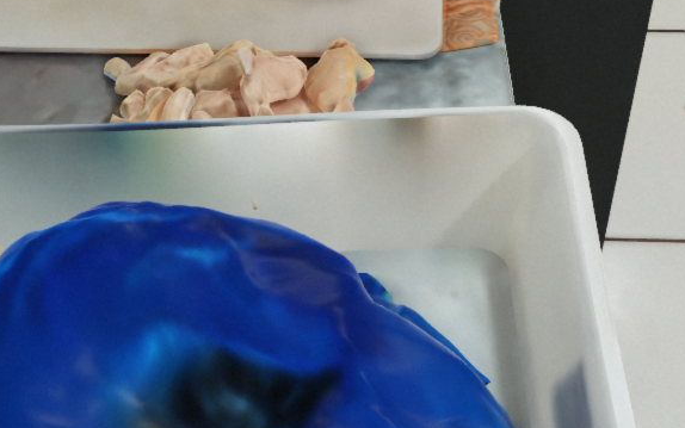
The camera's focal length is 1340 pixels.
At what distance from the camera does the surface at (427, 132) appear?
25.4 inches
depth of the surface at (351, 275)
21.9 inches
distance from the surface at (427, 132) to the meat trimming at pixel (287, 85)?
4.2 inches
How far into the scene is the meat trimming at pixel (287, 85), counting from the camera?
28.3 inches
For my depth test, please say which of the surface at (85, 329) and the surface at (619, 48) is the farther object.
The surface at (619, 48)
What's the camera depth reading for the surface at (388, 99)?
29.8 inches
Determine whether the surface at (142, 281) is located at a distance greater than 12 inches from the camera. Write 1 for yes and 0 for no.
1
